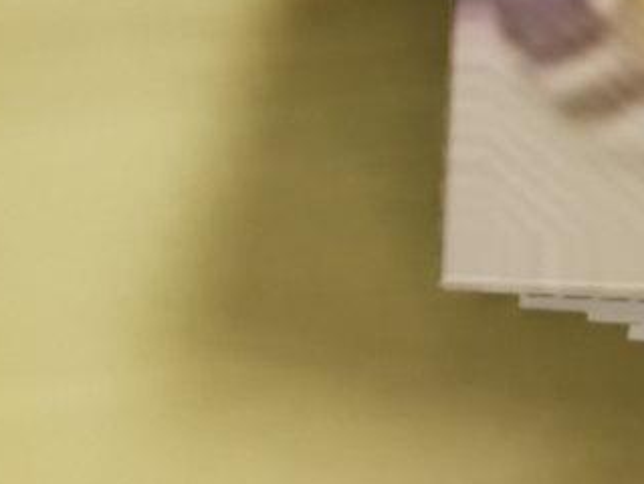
**How much distance separates the camera from the spot at (431, 202)?
A. 25.1 cm
B. 14.1 cm**
A. 25.1 cm

**Tell me how far into the scene the spot at (344, 442) sits, measured from the camera.
A. 49.3 cm
B. 24.4 cm**
B. 24.4 cm

**From this vantage point, how far off is the spot at (580, 434)?
A. 25.3 cm
B. 41.5 cm
C. 68.3 cm
D. 15.4 cm**
A. 25.3 cm

**Given 20 cm, is the spot at (404, 404) nearer the camera than that?
A. No
B. Yes**
A. No

**How far does the camera sit from the spot at (358, 41)?
A. 53.3 cm
B. 25.1 cm
C. 113.2 cm
D. 11.8 cm**
B. 25.1 cm

**How far from the camera would you say the spot at (590, 372) is?
A. 25.4 cm
B. 44.3 cm**
A. 25.4 cm

**If I'm looking through this camera, how far away is the spot at (511, 370)?
A. 25.1 cm
B. 9.8 cm
C. 15.7 cm**
A. 25.1 cm

**What distance separates the spot at (344, 442) from the spot at (590, 372)?
A. 3.9 cm
B. 2.0 cm
C. 1.1 cm
D. 7.4 cm**
A. 3.9 cm

